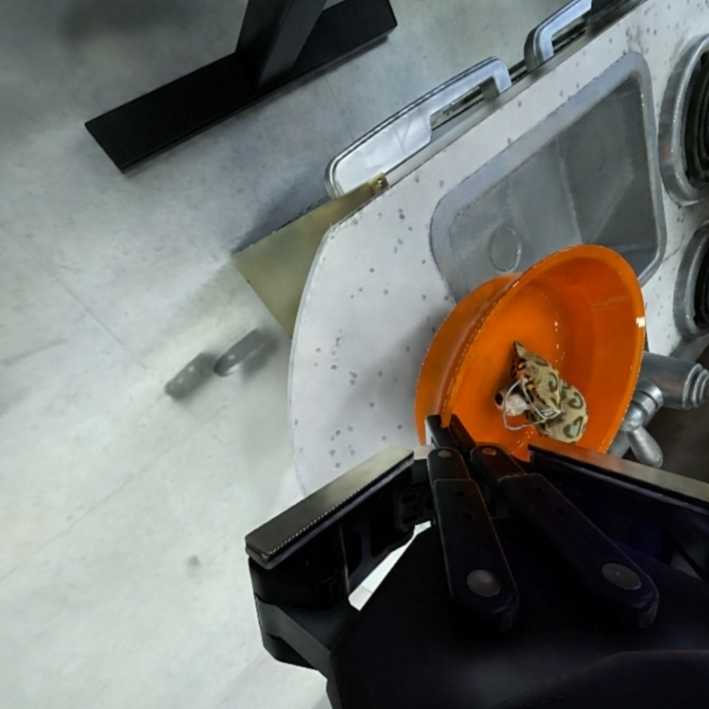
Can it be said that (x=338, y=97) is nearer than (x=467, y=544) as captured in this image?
No

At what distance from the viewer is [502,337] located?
0.203 metres

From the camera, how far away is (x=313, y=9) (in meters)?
0.492

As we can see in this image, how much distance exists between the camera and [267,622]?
75mm

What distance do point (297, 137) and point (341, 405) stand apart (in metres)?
0.690

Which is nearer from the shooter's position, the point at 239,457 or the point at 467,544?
the point at 467,544

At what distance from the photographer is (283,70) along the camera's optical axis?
0.625 meters

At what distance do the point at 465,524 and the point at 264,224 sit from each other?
2.383 ft

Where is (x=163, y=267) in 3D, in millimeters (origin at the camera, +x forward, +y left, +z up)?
(643, 340, 151)

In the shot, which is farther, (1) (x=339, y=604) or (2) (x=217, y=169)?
(2) (x=217, y=169)

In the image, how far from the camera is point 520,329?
0.210m

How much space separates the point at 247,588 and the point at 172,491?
1.085ft

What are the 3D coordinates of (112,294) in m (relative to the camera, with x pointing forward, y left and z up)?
(0.616, 0.412, 0.099)

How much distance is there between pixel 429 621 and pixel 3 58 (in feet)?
2.681

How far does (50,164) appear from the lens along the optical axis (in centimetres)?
55.9

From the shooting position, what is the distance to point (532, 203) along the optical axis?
0.338 metres

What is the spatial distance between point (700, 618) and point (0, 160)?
2.657 ft

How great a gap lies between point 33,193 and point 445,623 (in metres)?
0.759

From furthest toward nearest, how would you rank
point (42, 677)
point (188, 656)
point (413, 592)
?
point (188, 656) → point (42, 677) → point (413, 592)

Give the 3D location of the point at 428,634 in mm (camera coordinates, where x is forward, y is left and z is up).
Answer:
(58, -13, -50)

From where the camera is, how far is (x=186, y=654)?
0.776 metres

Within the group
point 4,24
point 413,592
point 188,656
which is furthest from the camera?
point 188,656

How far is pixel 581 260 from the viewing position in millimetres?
163
